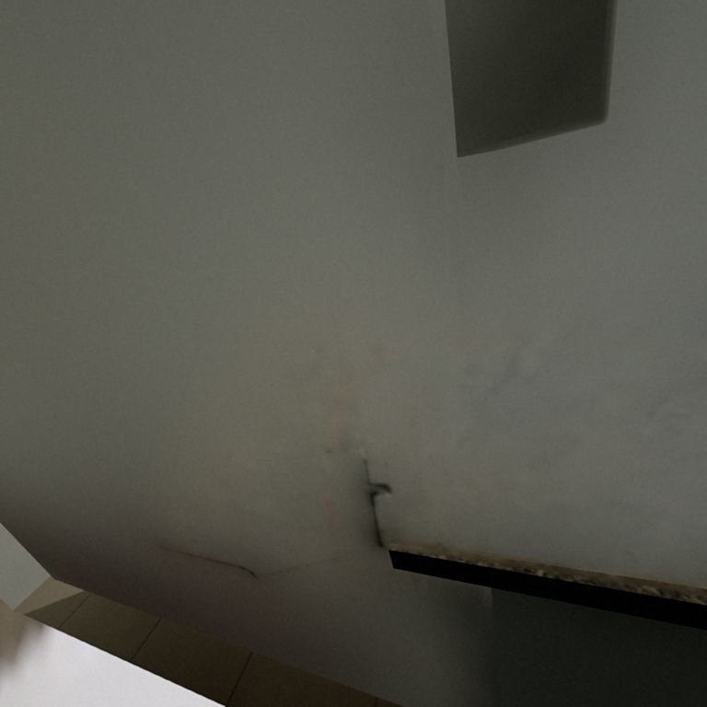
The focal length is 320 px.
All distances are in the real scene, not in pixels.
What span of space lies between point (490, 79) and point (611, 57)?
4.7 centimetres

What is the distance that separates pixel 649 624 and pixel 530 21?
0.429 meters

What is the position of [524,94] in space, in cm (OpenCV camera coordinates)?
(7.9, -11.9, 14.6)

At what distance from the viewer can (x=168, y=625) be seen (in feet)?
3.585

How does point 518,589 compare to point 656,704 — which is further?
point 656,704

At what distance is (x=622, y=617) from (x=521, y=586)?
3.37 inches

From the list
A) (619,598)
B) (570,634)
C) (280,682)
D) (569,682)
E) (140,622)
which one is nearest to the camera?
(619,598)

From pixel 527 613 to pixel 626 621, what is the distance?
3.06 inches

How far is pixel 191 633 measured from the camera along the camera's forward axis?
41.45 inches

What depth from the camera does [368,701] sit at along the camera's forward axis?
2.678 feet

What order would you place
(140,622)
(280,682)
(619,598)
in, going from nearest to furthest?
(619,598) < (280,682) < (140,622)

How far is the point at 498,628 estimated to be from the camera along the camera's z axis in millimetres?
335

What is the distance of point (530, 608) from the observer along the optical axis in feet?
1.002

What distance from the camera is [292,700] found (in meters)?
0.850

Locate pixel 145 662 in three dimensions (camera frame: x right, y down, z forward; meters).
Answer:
(-0.658, 0.979, 1.007)

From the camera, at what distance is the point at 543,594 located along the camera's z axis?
27.6 cm

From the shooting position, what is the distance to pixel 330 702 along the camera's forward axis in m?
0.829

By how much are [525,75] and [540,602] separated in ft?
1.319

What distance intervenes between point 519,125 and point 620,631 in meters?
0.410

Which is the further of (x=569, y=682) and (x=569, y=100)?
(x=569, y=682)

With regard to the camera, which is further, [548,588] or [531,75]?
[548,588]

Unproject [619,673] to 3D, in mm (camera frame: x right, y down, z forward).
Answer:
(257, 309, 307)

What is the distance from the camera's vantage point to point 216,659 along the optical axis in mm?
972
